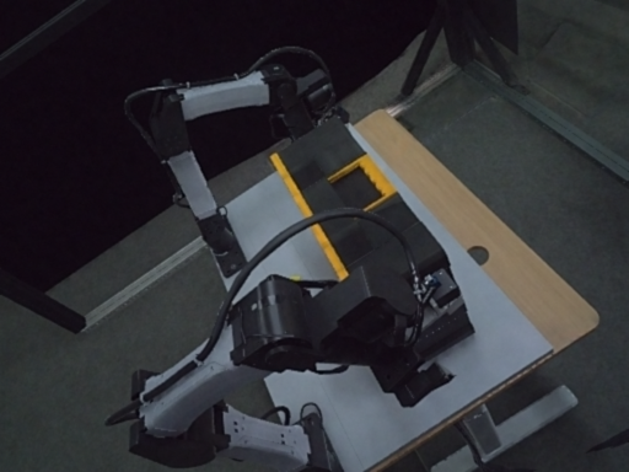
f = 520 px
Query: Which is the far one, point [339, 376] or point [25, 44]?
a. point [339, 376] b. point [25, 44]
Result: b
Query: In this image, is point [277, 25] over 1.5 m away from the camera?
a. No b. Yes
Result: b
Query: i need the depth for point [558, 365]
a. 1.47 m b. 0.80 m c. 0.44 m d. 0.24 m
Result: a
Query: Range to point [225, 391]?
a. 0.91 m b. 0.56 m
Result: b
